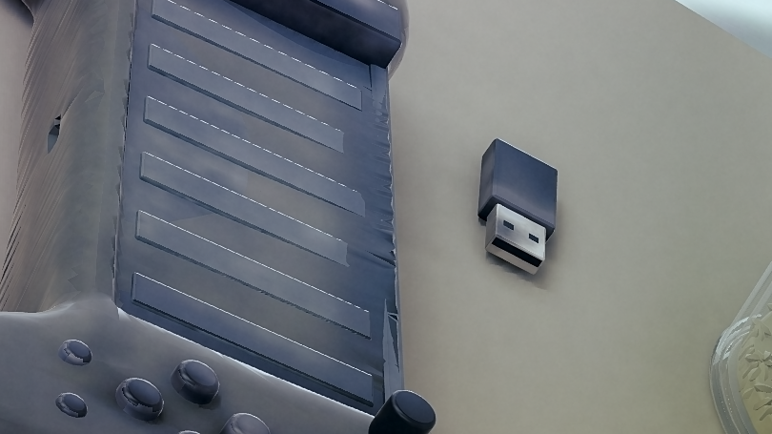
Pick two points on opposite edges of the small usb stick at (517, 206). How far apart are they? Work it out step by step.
Actual size ≈ 1.7 cm
Endpoints: (478, 203), (556, 209)
Size in the image = √((556 − 478)² + (209 − 203)²) = 78 px
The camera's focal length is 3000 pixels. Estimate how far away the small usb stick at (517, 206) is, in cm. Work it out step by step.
Distance = focal length × actual size / size in the image = 3000 × 1.7 / 78 = 65.4 cm
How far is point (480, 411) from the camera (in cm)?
56.9
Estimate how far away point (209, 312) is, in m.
0.49
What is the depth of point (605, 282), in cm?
62.9
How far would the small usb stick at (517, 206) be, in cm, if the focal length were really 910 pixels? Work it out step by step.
Distance = focal length × actual size / size in the image = 910 × 1.7 / 78 = 19.8 cm
